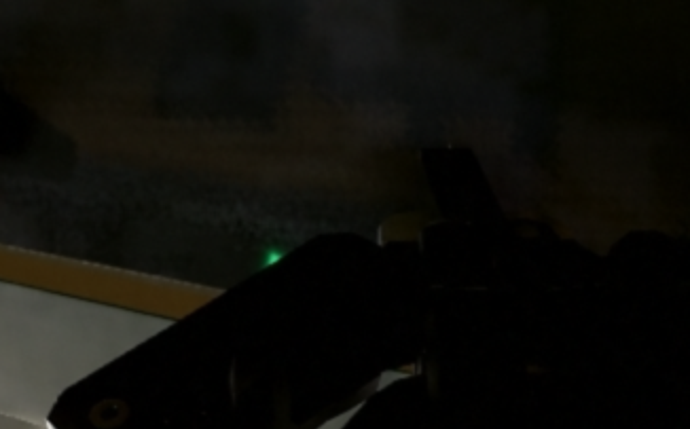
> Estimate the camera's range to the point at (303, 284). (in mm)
113
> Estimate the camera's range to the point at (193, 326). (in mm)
103
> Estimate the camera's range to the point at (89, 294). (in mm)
780
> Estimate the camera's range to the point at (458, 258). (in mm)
120
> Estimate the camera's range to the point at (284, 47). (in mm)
202
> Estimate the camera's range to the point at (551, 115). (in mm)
180
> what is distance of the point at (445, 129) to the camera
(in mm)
185
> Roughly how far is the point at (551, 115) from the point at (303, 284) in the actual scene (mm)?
94
